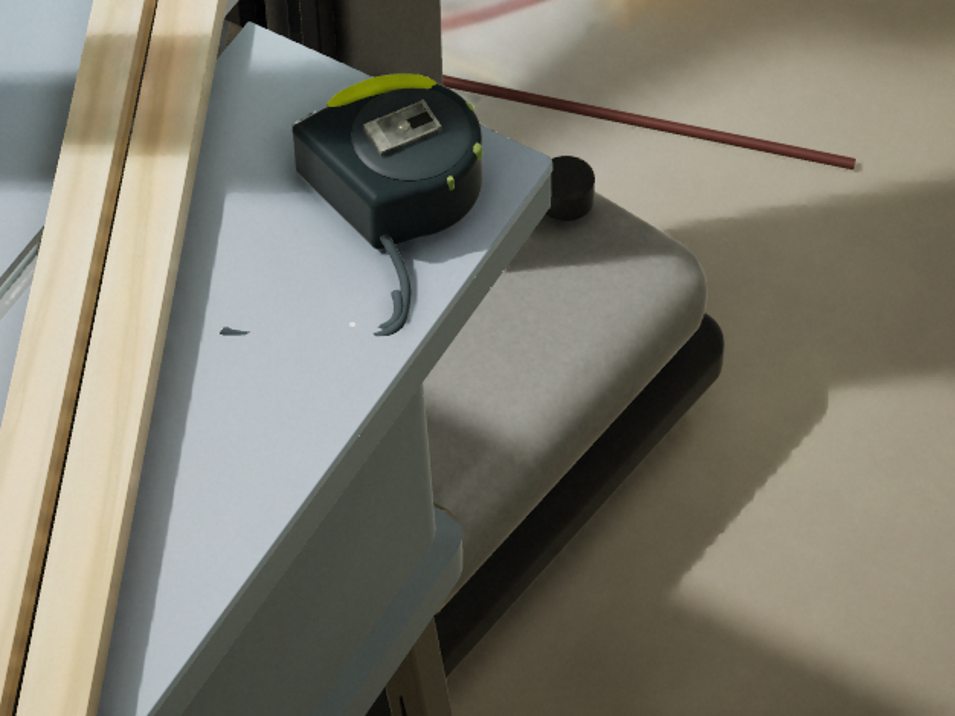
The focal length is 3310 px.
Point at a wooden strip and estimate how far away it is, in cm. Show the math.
Location: (185, 5)
Endpoints: (99, 295), (170, 309)
Apparent span = √((170 − 99)² + (309 − 295)²) = 72 px
Real span ≈ 3.2 cm
Depth = focal length × real span / apparent span = 3310 × 3.2 / 72 = 147.1 cm
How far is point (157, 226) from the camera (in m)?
1.45
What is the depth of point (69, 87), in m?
1.52
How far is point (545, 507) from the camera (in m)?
2.31
